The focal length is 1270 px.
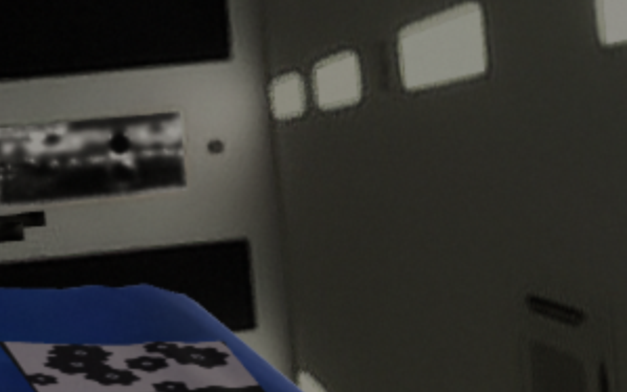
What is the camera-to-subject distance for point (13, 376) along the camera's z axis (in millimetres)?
224

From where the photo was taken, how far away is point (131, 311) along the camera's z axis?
0.274 m

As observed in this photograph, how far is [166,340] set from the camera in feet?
0.838

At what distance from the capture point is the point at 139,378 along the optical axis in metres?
0.230
